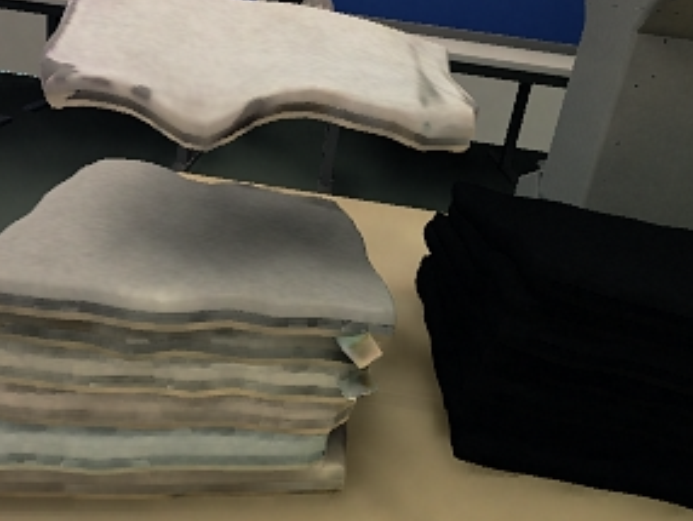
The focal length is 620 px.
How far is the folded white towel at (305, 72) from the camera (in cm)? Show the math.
Actual size: about 15.7 cm
Endpoints: (46, 44), (465, 90)
Size in the image = sqrt((465 - 46)^2 + (90 - 44)^2) = 422 px
Distance = focal length * actual size / size in the image = 620 * 15.7 / 422 = 23.1 cm
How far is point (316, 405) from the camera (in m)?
0.24
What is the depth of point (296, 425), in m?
0.24
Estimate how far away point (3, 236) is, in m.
0.23
